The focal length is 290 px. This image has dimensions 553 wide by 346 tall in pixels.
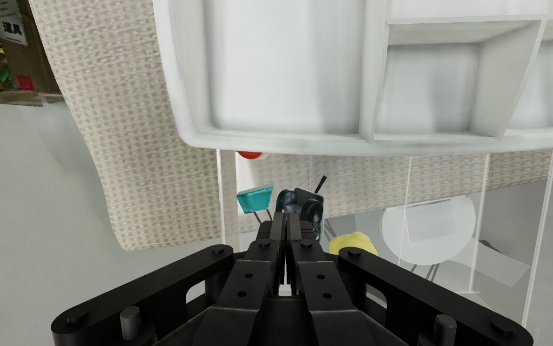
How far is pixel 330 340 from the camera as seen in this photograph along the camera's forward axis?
6.0 centimetres

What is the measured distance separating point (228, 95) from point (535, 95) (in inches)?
6.31

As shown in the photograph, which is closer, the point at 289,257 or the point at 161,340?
the point at 161,340

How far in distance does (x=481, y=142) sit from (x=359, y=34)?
7.8cm

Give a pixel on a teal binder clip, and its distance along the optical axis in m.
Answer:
(253, 198), 0.217 m

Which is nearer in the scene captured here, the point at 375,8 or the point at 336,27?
the point at 375,8

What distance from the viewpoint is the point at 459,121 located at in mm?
153

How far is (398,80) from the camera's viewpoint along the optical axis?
0.150 metres

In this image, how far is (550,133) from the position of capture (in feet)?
0.434

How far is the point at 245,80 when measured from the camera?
153mm

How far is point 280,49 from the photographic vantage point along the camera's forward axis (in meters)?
0.149

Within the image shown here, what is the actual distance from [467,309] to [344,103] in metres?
0.106

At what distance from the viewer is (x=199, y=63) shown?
0.141m

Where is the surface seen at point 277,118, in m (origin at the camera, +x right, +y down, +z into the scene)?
(0.001, -0.030, 0.157)

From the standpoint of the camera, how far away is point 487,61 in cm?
13.9

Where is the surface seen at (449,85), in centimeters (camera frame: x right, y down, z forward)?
(9.0, -4.5, 14.9)

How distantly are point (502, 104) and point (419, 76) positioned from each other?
39mm

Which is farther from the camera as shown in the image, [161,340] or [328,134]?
[328,134]
